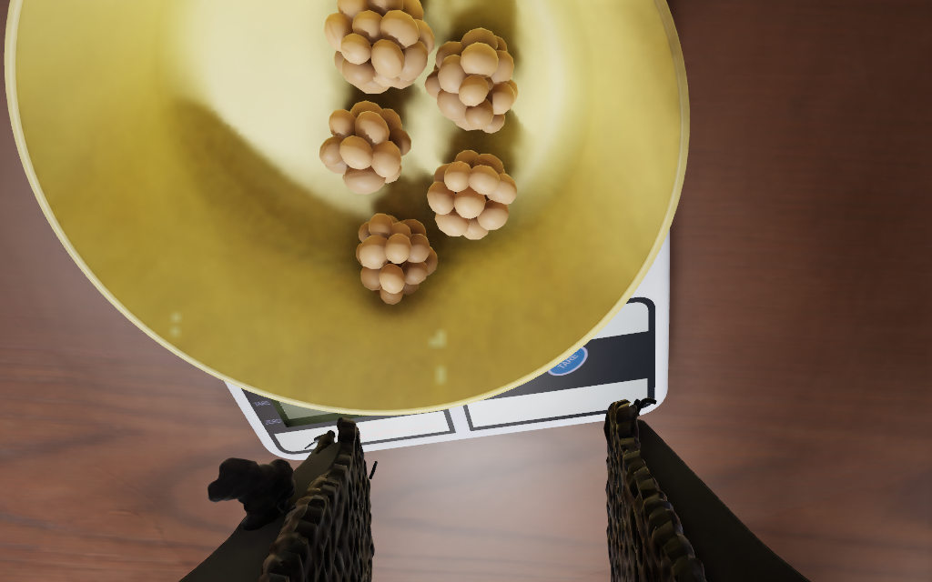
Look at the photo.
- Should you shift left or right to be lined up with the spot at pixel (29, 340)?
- left
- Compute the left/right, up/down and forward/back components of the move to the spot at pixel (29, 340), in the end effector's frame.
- left by 17 centimeters, down by 7 centimeters, forward by 13 centimeters
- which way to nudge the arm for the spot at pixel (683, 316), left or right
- right
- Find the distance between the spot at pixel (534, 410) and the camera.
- 25 centimeters
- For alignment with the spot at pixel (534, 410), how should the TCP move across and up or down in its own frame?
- right by 2 centimeters, down by 9 centimeters
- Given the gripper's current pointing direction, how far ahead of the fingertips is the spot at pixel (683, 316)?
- 14 centimeters
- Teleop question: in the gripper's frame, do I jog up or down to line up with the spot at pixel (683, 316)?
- down
